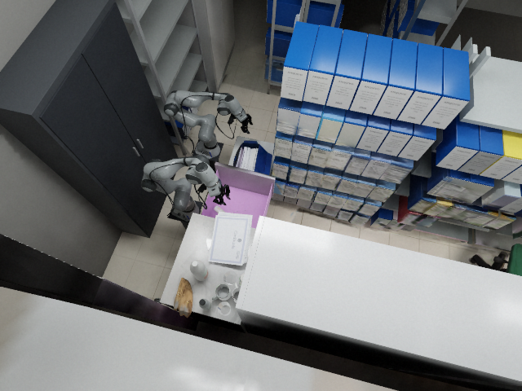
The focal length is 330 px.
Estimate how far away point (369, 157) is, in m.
2.250
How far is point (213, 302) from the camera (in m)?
1.847
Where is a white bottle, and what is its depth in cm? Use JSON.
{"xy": [203, 271], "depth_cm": 174.9}
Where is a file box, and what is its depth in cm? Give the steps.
Location: (310, 124)
Edges: (299, 117), (319, 122)
Apparent size = √((319 − 299)² + (122 − 117)²) = 21 px
Actual size ≈ 12.9 cm
Depth = focal length × actual size ÷ apparent size = 330 × 12.9 ÷ 21 = 202.7 cm
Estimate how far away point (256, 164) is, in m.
2.637
